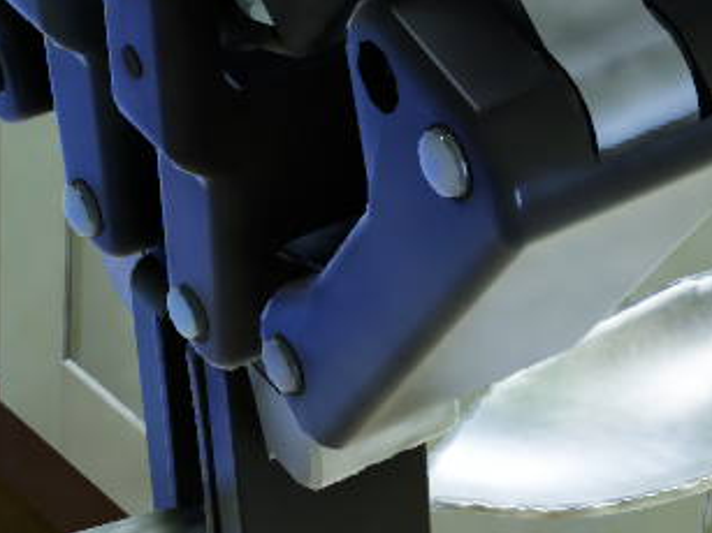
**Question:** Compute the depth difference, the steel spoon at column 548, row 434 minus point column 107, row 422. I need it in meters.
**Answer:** around -1.184 meters

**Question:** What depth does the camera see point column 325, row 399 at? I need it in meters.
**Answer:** around 0.294 meters

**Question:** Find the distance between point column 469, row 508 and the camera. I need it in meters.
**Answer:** around 0.355 meters

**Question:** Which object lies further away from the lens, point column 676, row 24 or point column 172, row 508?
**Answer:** point column 172, row 508

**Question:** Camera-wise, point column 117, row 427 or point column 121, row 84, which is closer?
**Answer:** point column 121, row 84

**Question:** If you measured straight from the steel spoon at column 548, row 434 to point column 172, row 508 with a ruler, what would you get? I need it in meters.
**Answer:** around 0.048 meters

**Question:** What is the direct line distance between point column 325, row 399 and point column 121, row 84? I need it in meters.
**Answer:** around 0.032 meters

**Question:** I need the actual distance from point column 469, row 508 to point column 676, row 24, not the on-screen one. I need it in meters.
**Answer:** around 0.106 meters

